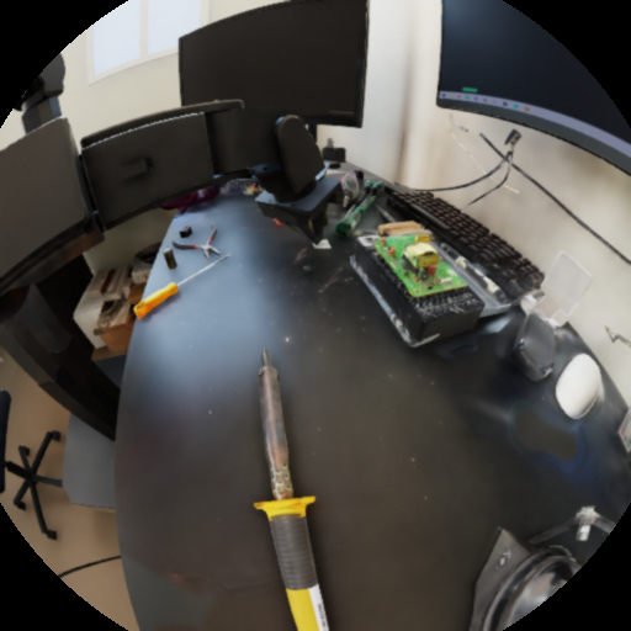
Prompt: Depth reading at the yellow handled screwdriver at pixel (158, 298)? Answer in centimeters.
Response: 27.0 centimeters

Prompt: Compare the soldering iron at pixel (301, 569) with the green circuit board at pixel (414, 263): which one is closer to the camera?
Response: the soldering iron

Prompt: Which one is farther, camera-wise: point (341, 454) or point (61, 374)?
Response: point (61, 374)

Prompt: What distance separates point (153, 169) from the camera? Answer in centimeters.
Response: 13.9 centimeters

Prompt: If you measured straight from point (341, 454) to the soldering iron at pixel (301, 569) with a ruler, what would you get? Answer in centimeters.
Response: 9.0 centimeters

